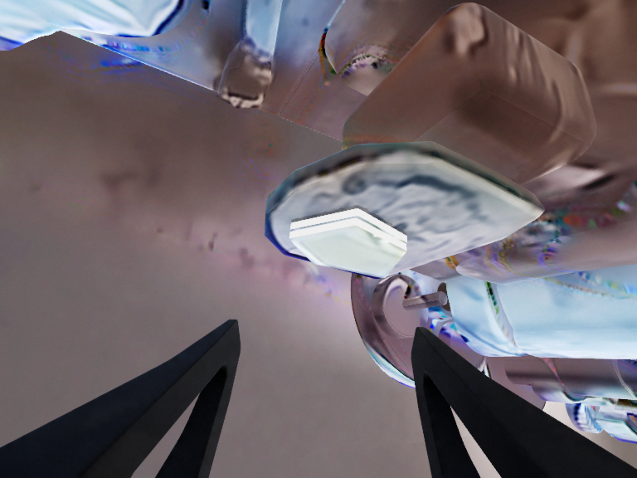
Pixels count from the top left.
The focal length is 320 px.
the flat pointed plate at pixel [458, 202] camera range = 0.103 metres
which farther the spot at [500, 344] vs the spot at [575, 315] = the spot at [500, 344]
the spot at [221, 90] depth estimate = 0.241 metres
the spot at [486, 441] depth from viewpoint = 0.064 metres
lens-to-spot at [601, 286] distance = 0.134 metres
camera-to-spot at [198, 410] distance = 0.095 metres
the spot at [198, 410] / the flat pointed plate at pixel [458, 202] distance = 0.102 metres
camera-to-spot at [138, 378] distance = 0.071 metres
